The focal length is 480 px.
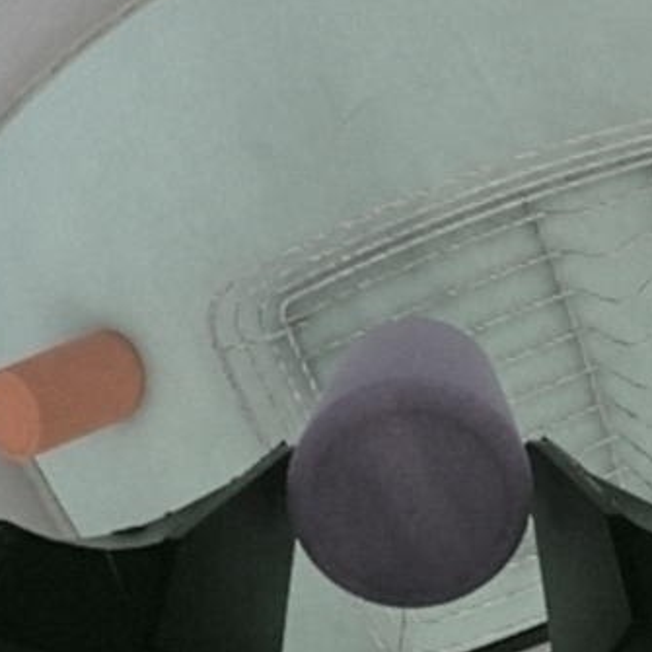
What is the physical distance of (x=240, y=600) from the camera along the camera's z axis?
0.089 meters

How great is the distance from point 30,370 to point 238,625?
280 millimetres

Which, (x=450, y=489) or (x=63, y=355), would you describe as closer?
(x=450, y=489)

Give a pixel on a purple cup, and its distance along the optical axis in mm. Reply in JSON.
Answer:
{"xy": [415, 514], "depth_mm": 105}

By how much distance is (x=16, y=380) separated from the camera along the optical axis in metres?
0.279

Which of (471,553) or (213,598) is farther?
(471,553)

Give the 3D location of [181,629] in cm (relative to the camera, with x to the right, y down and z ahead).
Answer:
(-2.6, 4.7, 6.5)

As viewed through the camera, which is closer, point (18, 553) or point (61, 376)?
point (18, 553)

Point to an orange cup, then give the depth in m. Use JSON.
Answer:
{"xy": [47, 396], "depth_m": 0.291}

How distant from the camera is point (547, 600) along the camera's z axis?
0.101 metres

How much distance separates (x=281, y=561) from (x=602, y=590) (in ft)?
0.272

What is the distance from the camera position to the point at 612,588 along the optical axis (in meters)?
0.063

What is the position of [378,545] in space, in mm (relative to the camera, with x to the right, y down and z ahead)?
(12, 53, 107)

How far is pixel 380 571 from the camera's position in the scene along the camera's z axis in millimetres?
107

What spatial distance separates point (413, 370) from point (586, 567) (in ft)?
0.198

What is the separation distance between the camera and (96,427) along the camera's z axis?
35.2 cm

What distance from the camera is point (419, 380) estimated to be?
106 mm

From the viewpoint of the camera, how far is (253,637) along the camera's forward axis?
0.302ft

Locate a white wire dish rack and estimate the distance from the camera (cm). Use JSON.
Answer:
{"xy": [211, 322], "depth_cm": 26.6}

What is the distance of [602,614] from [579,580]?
0.015 meters
